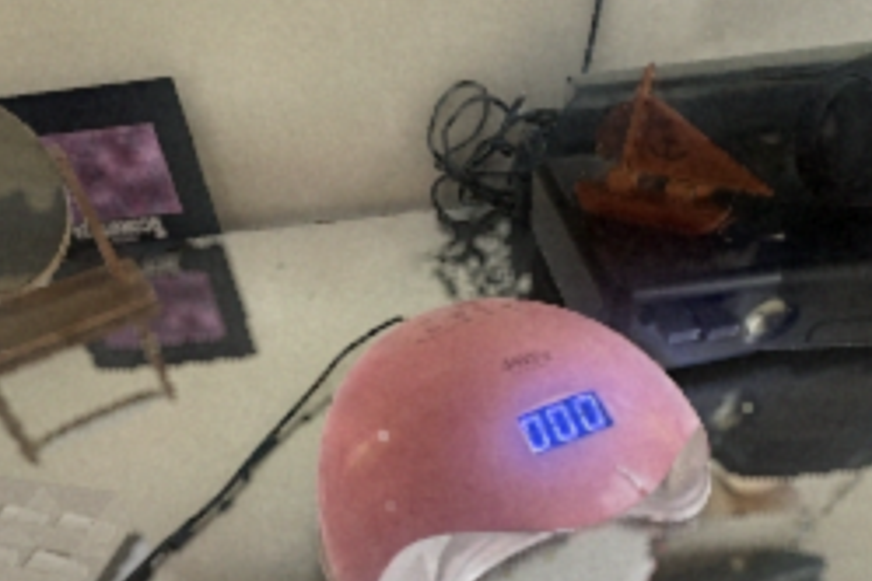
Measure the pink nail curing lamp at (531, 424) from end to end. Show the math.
Real size ≈ 18.5 cm
Endpoints: (315, 518), (661, 369)
Size in the image = √((661 − 315)² + (518 − 369)²) = 377 px
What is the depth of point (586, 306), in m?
0.406
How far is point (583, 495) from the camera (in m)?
0.243
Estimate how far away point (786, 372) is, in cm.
40.1
